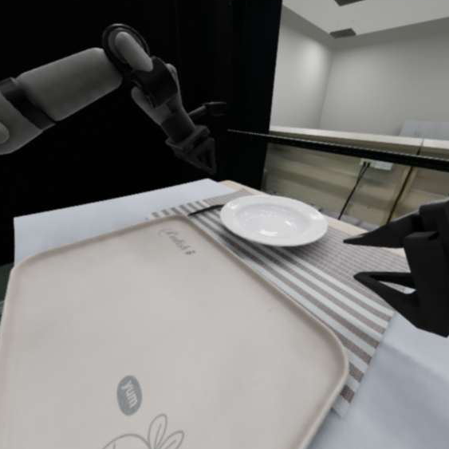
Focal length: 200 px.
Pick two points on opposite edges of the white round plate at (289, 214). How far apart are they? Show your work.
Real size: about 20.5 cm
Opposite edges: (220, 213), (327, 228)
Apparent size = sqrt((327 - 220)^2 + (228 - 213)^2) = 108 px
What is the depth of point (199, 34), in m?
1.466
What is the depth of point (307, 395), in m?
0.171
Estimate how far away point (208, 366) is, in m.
0.188
